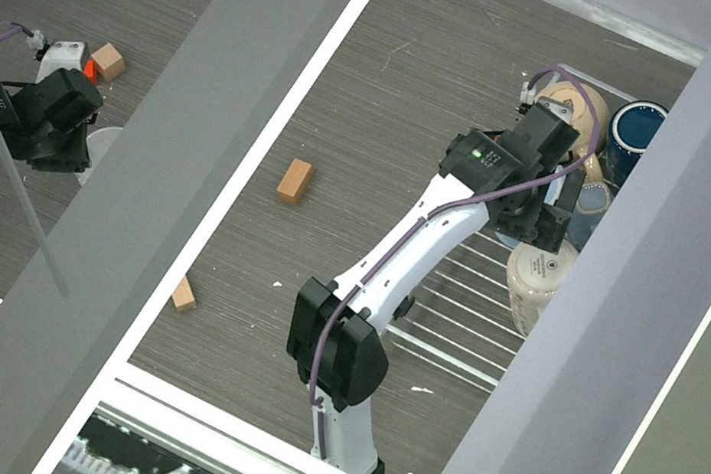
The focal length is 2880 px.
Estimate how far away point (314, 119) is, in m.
3.645
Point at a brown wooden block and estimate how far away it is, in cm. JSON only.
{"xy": [290, 188], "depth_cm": 357.1}
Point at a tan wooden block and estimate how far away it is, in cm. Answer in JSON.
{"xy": [107, 63], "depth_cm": 368.3}
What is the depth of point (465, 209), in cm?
299.3
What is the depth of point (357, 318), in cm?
295.1
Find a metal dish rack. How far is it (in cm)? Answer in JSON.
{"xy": [406, 305], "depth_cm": 341.0}
